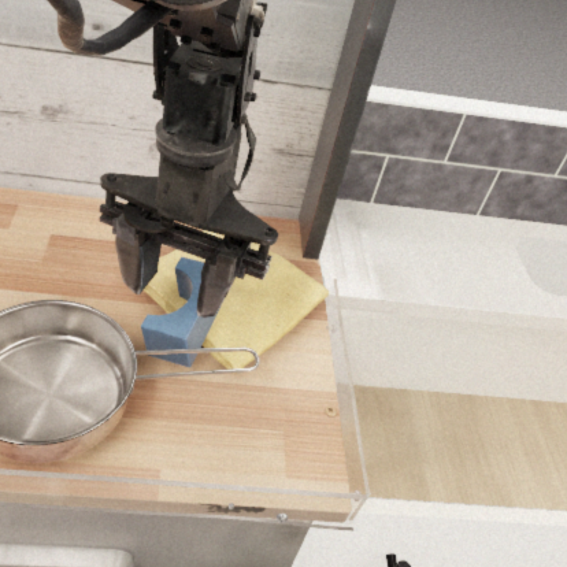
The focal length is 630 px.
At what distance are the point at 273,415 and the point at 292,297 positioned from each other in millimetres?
95

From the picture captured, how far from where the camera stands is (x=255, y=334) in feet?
1.35

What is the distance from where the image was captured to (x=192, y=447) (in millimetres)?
355

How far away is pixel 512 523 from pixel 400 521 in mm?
87

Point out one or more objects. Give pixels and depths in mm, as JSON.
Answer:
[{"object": "silver metal pan", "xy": [49, 385], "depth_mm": 363}]

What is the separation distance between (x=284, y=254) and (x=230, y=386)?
0.445 ft

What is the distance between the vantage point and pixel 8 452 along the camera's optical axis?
0.32 meters

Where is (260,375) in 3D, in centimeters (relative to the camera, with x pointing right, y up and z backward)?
(-1.5, -5.8, -40.0)

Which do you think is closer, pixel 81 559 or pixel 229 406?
pixel 229 406

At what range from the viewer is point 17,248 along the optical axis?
0.44 meters

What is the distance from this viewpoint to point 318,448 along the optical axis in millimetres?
371

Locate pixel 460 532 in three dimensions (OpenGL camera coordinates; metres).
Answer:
(0.137, -0.193, -0.505)

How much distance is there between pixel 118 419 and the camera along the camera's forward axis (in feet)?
1.15

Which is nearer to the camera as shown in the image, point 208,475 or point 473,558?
point 208,475

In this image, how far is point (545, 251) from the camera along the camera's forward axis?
57.8cm

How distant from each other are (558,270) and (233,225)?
0.39 meters

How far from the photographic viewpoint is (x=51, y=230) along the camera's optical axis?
459 mm
